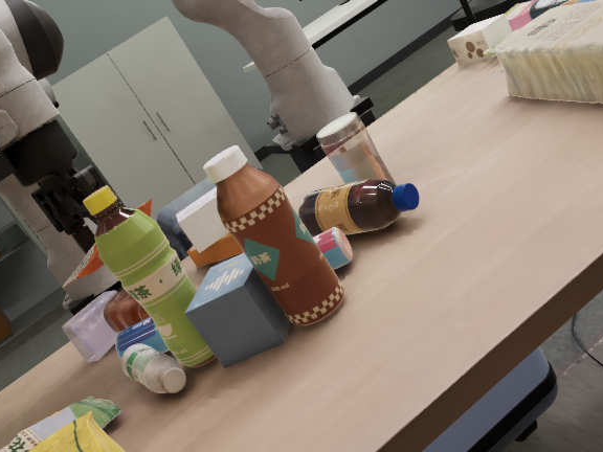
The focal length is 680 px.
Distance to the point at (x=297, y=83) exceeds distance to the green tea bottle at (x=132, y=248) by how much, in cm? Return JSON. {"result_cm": 60.7}
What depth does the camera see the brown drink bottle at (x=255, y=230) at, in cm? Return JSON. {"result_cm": 60.9}
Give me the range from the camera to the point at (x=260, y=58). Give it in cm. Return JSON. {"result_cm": 125.5}
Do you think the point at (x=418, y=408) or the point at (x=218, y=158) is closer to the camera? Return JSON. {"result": "point at (x=418, y=408)"}
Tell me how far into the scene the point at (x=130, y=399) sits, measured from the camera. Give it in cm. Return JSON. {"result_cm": 73.3}
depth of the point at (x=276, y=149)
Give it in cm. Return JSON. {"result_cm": 139.2}
